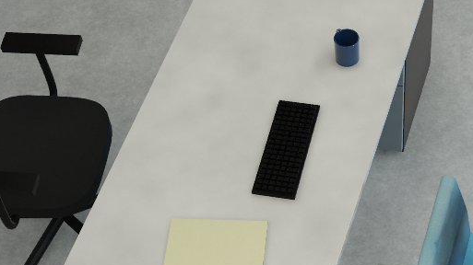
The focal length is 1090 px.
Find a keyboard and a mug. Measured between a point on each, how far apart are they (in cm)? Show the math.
Keyboard: pixel (283, 168), depth: about 319.9 cm
Mug: pixel (346, 51), depth: about 337.6 cm
Offset in the image plane: about 42.0 cm
Depth offset = 337.6 - 319.9 = 17.7 cm
Straight-line distance = sqrt(offset in the image plane^2 + depth offset^2) = sqrt(42.0^2 + 17.7^2) = 45.6 cm
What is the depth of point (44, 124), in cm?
368.7
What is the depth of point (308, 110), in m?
3.322
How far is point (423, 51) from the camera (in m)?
4.127
